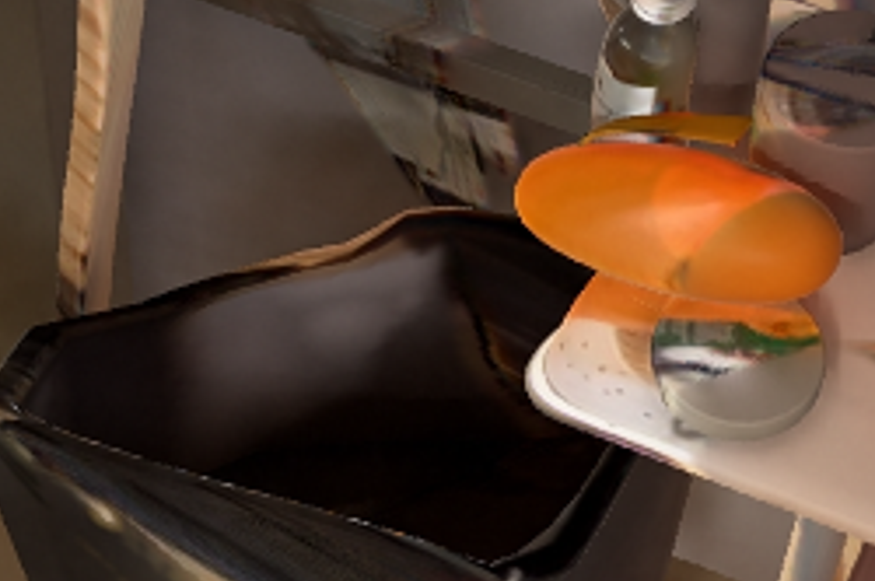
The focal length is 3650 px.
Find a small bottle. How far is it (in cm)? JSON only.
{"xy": [642, 29], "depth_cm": 210.0}
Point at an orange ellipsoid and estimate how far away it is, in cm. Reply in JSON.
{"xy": [750, 243], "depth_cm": 207.2}
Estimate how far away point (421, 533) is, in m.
2.544
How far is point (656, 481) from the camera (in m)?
2.390
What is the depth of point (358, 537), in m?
2.234
